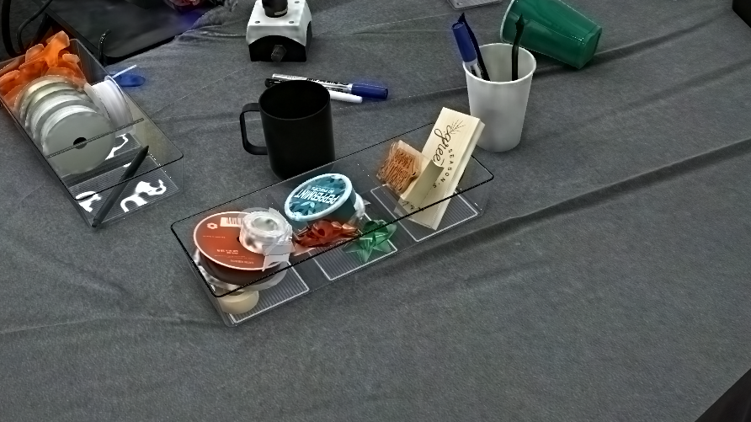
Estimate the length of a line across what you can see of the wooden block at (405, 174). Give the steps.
True size ≈ 5.1 cm
Edges: (394, 192), (420, 152)
Size in pixels = √((420 − 394)² + (192 − 152)²) = 48 px
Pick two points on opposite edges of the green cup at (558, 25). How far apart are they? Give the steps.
True size ≈ 13.5 cm
Edges: (507, 8), (599, 39)
Size in pixels = √((599 − 507)² + (39 − 8)²) = 97 px
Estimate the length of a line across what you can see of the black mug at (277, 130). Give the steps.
True size ≈ 11.3 cm
Edges: (241, 135), (332, 124)
Size in pixels = √((332 − 241)² + (135 − 124)²) = 92 px
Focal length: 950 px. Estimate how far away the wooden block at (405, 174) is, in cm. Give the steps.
Distance from the camera = focal length × true size ÷ size in pixels = 950 × 5.1 ÷ 48 = 100.9 cm
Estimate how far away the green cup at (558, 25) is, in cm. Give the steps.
Distance from the camera = focal length × true size ÷ size in pixels = 950 × 13.5 ÷ 97 = 132.2 cm
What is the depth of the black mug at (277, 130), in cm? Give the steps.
Distance from the camera = focal length × true size ÷ size in pixels = 950 × 11.3 ÷ 92 = 116.7 cm
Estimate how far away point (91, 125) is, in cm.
111.9
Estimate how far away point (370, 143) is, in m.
1.198
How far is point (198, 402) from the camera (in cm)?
88.4
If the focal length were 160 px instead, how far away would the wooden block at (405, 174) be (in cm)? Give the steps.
Distance from the camera = focal length × true size ÷ size in pixels = 160 × 5.1 ÷ 48 = 17.0 cm
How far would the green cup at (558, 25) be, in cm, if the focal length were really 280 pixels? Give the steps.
Distance from the camera = focal length × true size ÷ size in pixels = 280 × 13.5 ÷ 97 = 39.0 cm
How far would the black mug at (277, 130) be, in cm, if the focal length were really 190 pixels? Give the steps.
Distance from the camera = focal length × true size ÷ size in pixels = 190 × 11.3 ÷ 92 = 23.3 cm
